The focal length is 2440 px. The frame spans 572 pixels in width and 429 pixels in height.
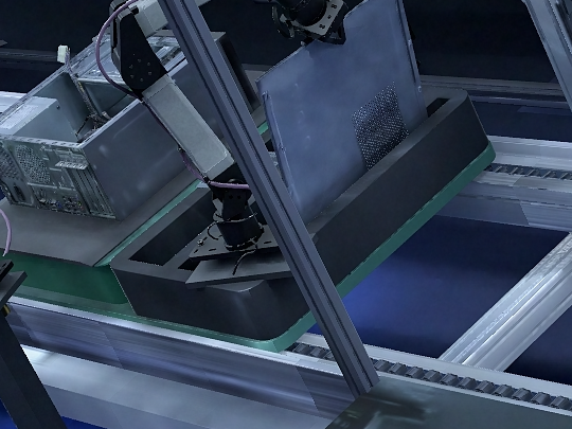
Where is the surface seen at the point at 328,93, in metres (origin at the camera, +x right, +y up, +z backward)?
(0.070, 0.198, -4.005)

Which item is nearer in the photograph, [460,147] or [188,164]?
[188,164]

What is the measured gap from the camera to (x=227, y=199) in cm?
391.9

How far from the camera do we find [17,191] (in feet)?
14.911

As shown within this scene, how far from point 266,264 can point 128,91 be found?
14.45 inches

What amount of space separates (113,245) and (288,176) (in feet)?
1.433

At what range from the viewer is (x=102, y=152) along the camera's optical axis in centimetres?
429.1

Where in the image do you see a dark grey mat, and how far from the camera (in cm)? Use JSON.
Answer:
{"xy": [75, 230], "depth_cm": 438.7}

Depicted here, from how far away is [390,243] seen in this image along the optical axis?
4.111 metres

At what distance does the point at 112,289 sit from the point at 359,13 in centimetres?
69.7

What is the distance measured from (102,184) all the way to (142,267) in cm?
21.3

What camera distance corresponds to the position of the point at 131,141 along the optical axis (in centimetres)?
433.1

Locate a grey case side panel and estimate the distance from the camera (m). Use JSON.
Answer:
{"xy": [334, 76], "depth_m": 4.001}

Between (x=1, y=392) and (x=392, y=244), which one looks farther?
(x=1, y=392)

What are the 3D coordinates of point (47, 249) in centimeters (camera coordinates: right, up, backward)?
(-42.8, -6.3, -436.8)

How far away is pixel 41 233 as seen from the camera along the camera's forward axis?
443.6cm

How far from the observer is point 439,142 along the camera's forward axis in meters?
4.169

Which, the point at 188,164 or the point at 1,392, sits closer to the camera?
the point at 188,164

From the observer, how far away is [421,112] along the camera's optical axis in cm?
419.1

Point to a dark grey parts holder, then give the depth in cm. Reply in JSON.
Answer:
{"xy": [425, 157], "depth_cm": 415.1}
